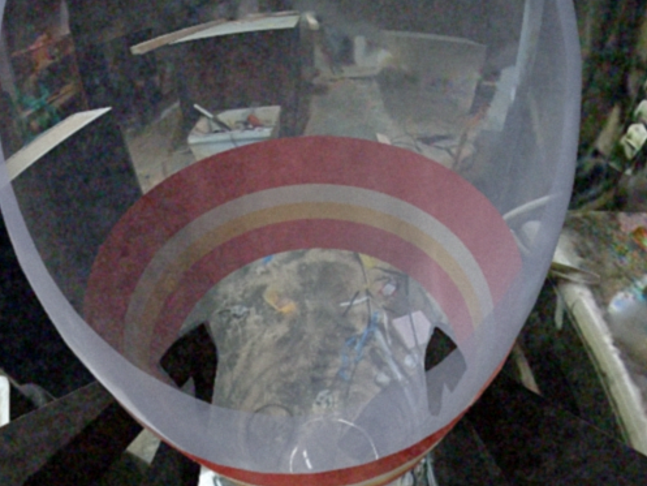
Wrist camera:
Does the gap between the lens and the empty plastic bottle at (x=231, y=107) exceed 1 inch? Answer: yep
Find the depth of the spot at pixel (x=125, y=441). Reply in plain English. Answer: Approximately 1.7 inches.
How far off is the spot at pixel (x=569, y=409) from whoever took this picture? Reply in plain English. Answer: About 15.4 inches from the camera.
Give me the range from the camera to the spot at pixel (x=445, y=468). Reply in plain English. Answer: Roughly 2.4 inches.
How far away does the spot at pixel (x=0, y=385) sit from the point where this was shot? Reply in plain English. Answer: Close to 8.4 inches.
